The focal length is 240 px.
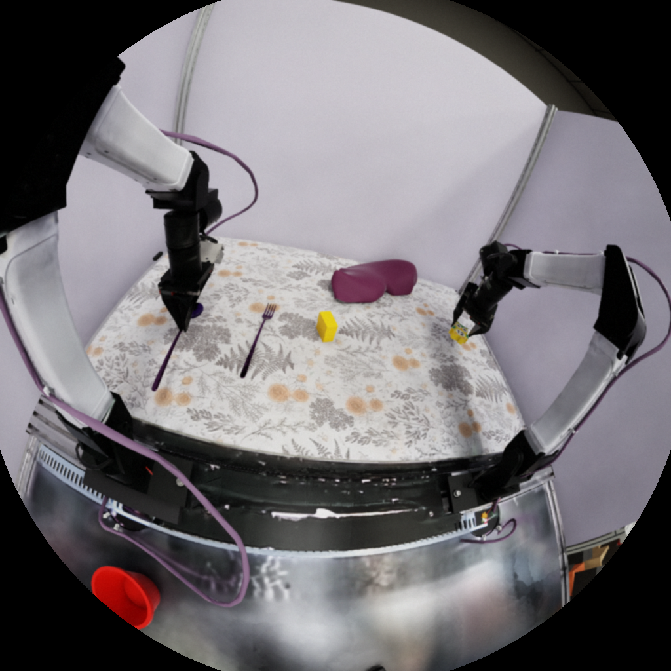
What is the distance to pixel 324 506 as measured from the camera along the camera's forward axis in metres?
0.303

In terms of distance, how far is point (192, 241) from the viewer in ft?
1.010

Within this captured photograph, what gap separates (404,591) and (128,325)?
74.4 centimetres

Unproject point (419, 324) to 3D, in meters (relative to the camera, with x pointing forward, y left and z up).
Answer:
(0.700, -0.251, 0.034)

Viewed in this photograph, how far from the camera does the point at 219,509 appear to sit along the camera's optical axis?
0.256 m

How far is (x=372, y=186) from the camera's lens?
0.689 m

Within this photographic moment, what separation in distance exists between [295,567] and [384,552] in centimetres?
13.7

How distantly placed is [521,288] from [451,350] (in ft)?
0.946

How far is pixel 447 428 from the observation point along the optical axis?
458 mm

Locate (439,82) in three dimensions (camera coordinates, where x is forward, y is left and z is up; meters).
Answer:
(0.406, -0.317, 0.772)

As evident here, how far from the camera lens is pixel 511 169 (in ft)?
1.905

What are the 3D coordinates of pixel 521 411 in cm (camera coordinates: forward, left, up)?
(58.6, -58.3, -24.0)

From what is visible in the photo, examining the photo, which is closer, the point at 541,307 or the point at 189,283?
the point at 189,283

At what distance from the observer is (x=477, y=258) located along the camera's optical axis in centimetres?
86.8

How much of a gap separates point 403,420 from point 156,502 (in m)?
0.454

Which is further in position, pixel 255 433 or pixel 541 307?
pixel 541 307

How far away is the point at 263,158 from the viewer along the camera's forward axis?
23.92 inches

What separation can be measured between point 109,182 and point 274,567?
0.841 metres

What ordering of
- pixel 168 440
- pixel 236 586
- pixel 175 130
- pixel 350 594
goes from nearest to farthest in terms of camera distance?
pixel 236 586
pixel 350 594
pixel 168 440
pixel 175 130

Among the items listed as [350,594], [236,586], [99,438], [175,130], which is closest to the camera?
[99,438]

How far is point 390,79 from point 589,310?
0.856 m

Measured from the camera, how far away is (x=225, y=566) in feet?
0.658
